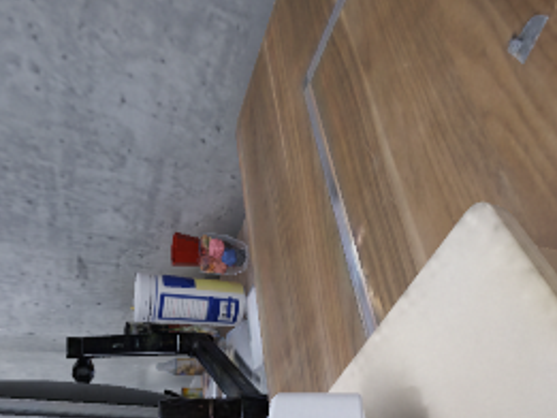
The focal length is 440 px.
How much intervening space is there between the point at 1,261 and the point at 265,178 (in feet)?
2.606

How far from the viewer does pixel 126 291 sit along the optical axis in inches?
50.46

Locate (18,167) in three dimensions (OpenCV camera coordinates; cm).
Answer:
(-47.1, -4.9, 95.3)

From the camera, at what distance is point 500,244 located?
11.2 cm

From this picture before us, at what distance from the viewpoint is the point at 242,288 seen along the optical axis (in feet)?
3.310

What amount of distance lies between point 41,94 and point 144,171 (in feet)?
0.670

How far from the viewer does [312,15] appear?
1.989 ft

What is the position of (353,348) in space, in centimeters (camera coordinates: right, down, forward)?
(7.2, 12.9, 37.3)

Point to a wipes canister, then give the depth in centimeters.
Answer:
(156,293), 93.2 centimeters

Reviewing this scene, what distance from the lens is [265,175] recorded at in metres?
0.694

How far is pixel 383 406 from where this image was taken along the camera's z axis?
143 millimetres

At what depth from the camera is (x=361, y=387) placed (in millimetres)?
158

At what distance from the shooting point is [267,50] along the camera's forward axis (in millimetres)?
772

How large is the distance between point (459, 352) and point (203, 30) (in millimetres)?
757
